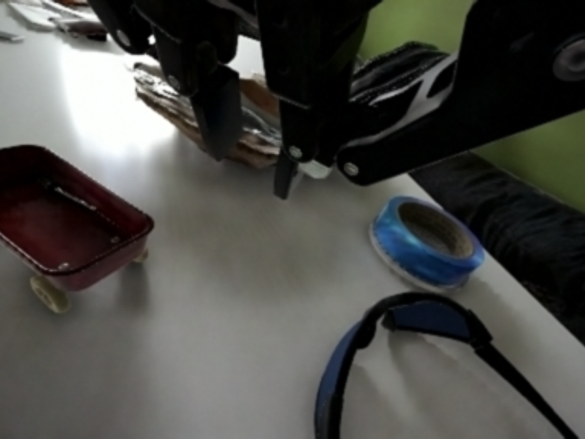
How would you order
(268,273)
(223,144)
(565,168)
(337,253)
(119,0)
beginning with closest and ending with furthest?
(119,0), (223,144), (268,273), (337,253), (565,168)

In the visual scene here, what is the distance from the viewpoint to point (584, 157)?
63.1 cm

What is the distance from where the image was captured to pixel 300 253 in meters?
0.215

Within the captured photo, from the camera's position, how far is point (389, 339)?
0.177 metres

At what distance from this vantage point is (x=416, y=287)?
8.84 inches

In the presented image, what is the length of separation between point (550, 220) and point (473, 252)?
53.5cm

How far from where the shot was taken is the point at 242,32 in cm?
147.3

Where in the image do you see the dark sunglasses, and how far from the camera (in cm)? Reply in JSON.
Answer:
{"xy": [418, 319], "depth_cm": 18.3}

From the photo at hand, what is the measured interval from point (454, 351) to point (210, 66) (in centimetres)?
22.8

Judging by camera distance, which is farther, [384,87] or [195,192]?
[384,87]

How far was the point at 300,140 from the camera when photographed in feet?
0.252

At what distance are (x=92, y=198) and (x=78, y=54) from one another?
0.397 m

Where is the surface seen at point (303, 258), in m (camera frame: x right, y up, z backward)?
(0.009, -0.031, -0.212)

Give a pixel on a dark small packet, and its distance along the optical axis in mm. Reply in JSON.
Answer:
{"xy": [90, 32], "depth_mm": 438}

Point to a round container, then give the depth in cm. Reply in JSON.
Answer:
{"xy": [380, 250], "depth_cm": 23.9}

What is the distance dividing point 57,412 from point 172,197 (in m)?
0.150

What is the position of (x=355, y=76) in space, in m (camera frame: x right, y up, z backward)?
(0.211, 0.473, -0.864)

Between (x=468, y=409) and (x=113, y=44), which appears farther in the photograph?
(x=113, y=44)

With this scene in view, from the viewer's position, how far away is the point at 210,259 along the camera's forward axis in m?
0.186

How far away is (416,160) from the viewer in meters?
0.061
